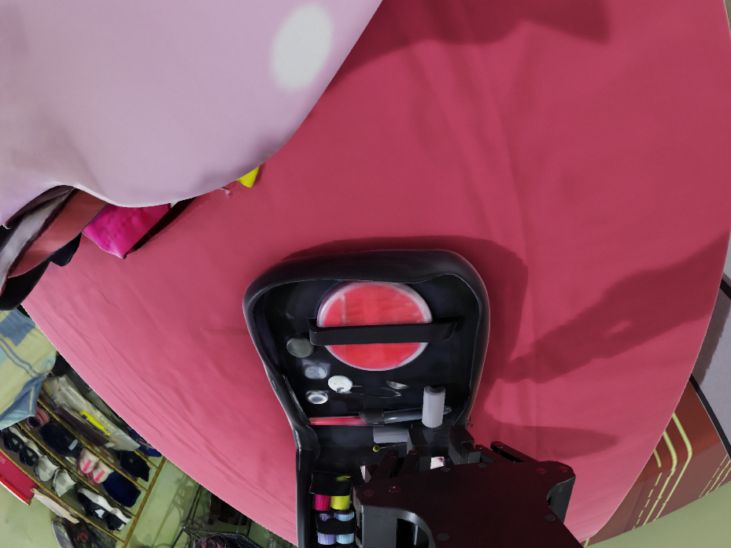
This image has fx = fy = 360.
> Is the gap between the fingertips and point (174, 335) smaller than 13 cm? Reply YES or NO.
NO
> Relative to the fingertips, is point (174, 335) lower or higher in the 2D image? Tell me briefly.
Point (174, 335) is higher in the 2D image.
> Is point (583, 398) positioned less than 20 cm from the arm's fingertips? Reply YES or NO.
YES
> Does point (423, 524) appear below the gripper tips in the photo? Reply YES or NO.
YES.
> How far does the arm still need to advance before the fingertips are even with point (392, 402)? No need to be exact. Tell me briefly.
Estimated 3 cm.
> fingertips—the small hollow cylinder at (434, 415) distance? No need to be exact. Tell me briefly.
roughly 2 cm
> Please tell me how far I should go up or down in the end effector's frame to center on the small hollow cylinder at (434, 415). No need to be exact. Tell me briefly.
Go 1 cm up.
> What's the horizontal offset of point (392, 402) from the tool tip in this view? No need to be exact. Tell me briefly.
Estimate: 2 cm to the left.
